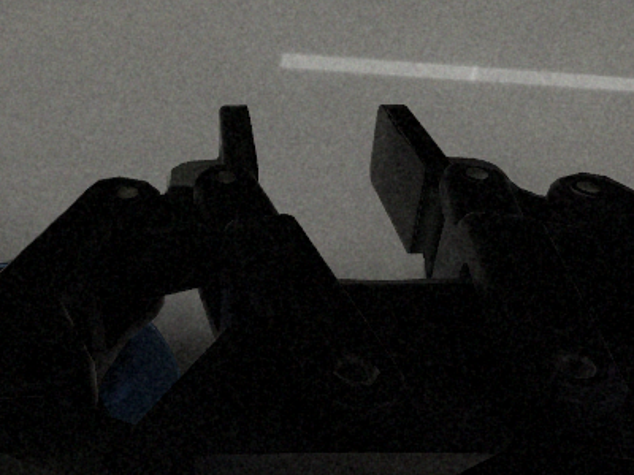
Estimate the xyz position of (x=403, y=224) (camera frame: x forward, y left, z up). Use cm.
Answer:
(15.5, -1.9, 0.3)

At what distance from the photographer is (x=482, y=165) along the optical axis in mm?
137

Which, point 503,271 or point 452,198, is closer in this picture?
point 503,271

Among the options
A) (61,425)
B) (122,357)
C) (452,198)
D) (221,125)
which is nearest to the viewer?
(61,425)

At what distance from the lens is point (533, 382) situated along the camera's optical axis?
8.2 centimetres

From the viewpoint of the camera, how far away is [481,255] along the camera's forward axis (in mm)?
104

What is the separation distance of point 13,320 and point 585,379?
0.232 ft

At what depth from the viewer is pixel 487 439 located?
0.266 ft

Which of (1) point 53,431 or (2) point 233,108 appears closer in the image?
(1) point 53,431

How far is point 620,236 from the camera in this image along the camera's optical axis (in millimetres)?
125

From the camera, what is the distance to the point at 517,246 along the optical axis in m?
0.105

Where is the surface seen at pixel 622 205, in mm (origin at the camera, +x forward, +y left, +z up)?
(128, -53, 6)

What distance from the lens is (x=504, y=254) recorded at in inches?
4.05

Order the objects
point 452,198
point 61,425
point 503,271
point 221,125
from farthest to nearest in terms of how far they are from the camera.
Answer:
point 221,125 > point 452,198 > point 503,271 > point 61,425

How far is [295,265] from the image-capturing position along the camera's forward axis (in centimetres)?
9.5

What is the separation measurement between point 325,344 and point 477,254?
34mm

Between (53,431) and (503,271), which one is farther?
(503,271)

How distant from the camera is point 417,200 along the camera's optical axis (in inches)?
5.72

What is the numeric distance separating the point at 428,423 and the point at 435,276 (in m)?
0.052

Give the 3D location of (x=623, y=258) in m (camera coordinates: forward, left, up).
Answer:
(0.135, -0.056, -0.004)

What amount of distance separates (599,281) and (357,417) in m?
0.086

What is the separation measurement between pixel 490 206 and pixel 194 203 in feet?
0.178
